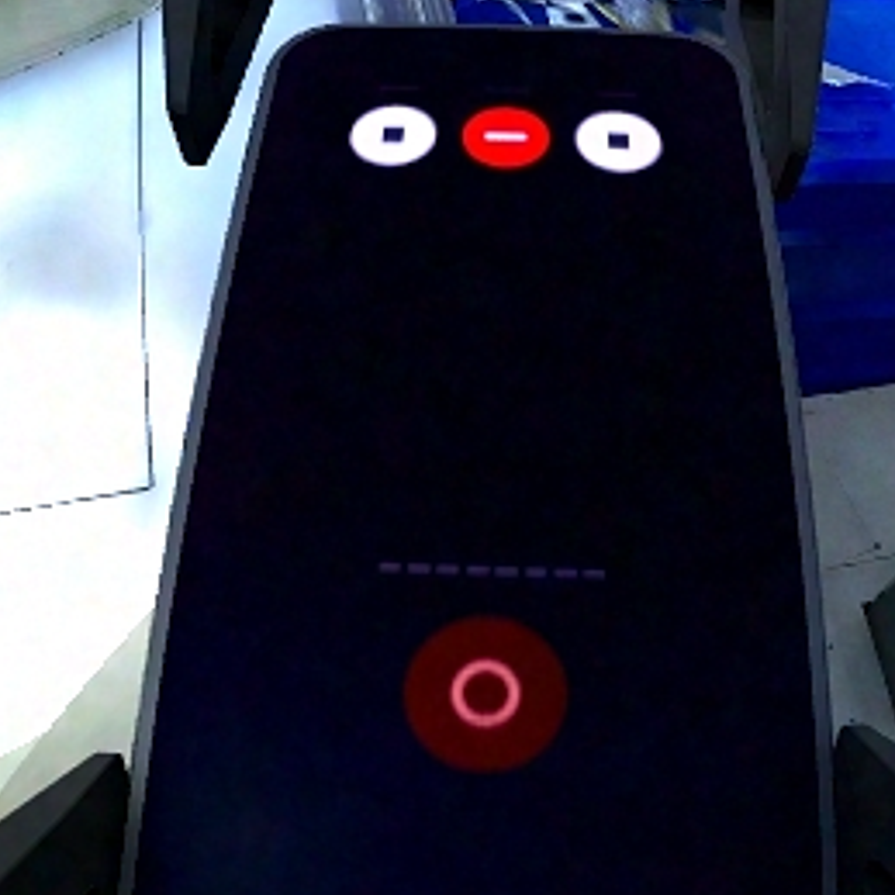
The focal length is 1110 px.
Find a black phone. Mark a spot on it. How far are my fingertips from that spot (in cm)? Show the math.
Where the fingertips would meet: pixel (480, 792), depth ≈ 11.2 cm
Black phone: pixel (492, 589), depth ≈ 11.9 cm
Ahead = object depth − fingertip depth = 11.9 − 11.2 = 0.7 cm
Right of the fingertips ≈ 0.1 cm
Down from the fingertips ≈ -2.1 cm
Total distance = √(ahead² + right² + down²) = √(0.7² + 0.1² + (-2.1)²) = 2.2 cm
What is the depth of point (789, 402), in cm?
13.1
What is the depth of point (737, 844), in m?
0.105
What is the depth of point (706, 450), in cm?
12.8
